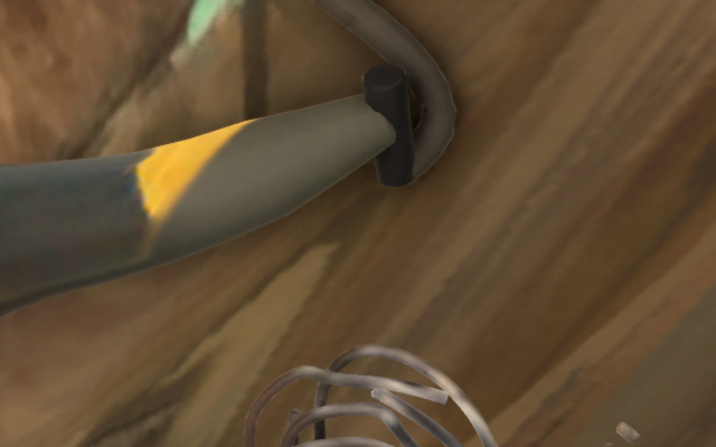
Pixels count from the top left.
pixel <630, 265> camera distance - 16 centimetres.
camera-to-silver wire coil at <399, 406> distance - 10 centimetres.
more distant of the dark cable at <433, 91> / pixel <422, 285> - Pixel <422, 285>.
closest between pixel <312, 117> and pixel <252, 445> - Pixel <252, 445>.
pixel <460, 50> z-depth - 15 centimetres.
